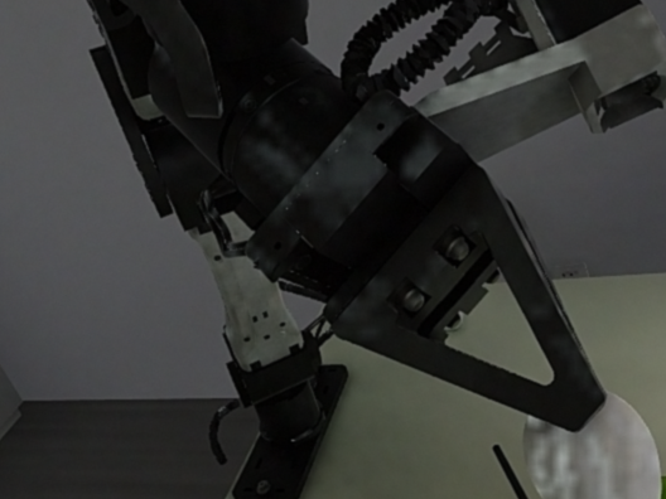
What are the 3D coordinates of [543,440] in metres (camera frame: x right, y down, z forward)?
(0.064, 0.058, 0.226)

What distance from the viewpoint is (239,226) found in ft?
2.019

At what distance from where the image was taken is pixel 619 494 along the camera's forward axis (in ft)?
0.727

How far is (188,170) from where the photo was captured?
22.22 inches

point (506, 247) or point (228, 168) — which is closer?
point (506, 247)

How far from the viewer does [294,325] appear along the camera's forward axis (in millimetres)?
731

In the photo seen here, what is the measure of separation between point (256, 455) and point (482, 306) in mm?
335

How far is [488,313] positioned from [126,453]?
138.3 centimetres

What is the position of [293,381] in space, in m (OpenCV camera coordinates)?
(-0.037, 0.130, 0.766)

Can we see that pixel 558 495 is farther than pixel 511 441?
No

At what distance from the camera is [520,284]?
0.224 metres

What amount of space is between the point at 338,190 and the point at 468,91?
0.188ft

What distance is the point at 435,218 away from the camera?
0.230 metres

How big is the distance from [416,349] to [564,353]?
0.044 meters

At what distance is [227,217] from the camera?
1.986 feet

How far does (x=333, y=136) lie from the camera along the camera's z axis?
0.254 metres

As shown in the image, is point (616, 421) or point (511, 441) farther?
point (511, 441)
